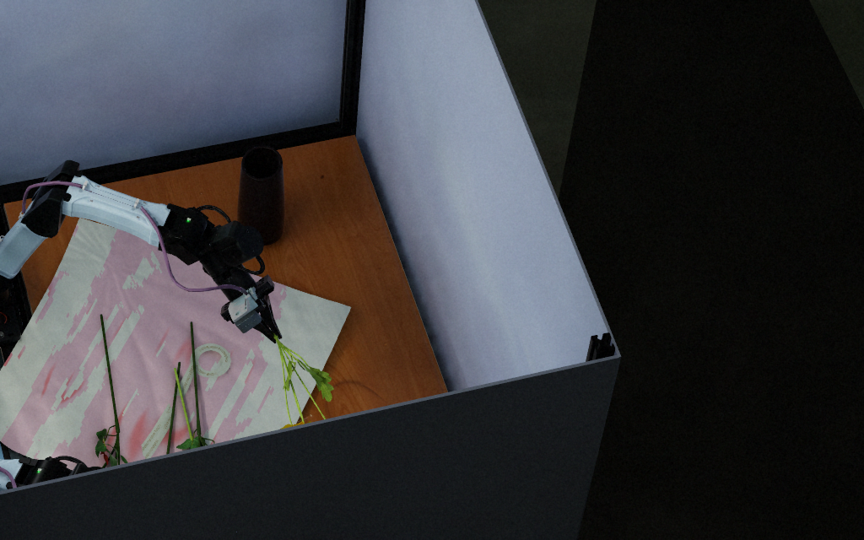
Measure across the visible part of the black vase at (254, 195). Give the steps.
Actual size ≈ 8.8 cm
Edges: (237, 195), (284, 195)
Apparent size = 284 - 237 = 47 px
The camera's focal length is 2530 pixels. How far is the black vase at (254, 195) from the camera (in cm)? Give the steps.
Depth = focal length × actual size / apparent size = 2530 × 8.8 / 47 = 473.7 cm
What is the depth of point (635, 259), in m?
5.87
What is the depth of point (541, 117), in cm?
539.1
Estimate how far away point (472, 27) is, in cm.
408.8
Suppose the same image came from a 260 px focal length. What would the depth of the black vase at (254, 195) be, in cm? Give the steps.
Depth = focal length × actual size / apparent size = 260 × 8.8 / 47 = 48.7 cm
